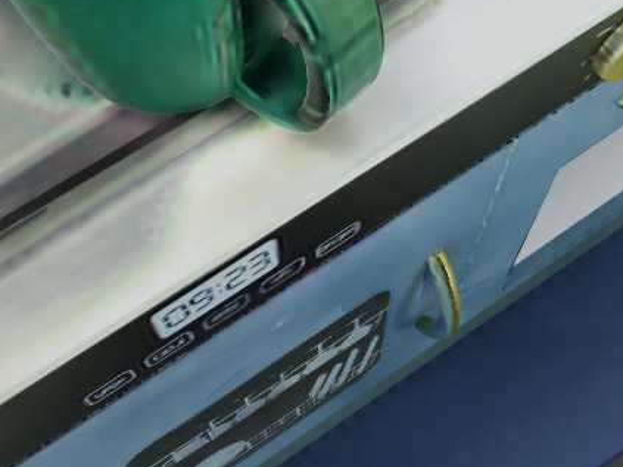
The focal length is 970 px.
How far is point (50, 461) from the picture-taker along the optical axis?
36.6cm

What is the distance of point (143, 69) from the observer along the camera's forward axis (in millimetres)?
280

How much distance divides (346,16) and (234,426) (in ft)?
0.996

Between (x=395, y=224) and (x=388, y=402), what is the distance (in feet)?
1.164

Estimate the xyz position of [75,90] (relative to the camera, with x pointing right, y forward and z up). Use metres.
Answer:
(-0.080, 0.329, 0.048)

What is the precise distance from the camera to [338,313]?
1.453ft

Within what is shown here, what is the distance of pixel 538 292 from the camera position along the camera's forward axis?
0.747 m

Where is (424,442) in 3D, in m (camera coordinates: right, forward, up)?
(0.083, 0.703, -0.153)

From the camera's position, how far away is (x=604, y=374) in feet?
2.369

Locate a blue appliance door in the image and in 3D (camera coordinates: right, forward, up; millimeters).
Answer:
(289, 351), at (-10, 446, -54)

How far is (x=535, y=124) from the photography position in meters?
0.391

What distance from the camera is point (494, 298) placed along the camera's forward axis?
0.664 m

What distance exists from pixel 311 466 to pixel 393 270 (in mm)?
300

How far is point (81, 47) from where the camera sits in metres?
0.273
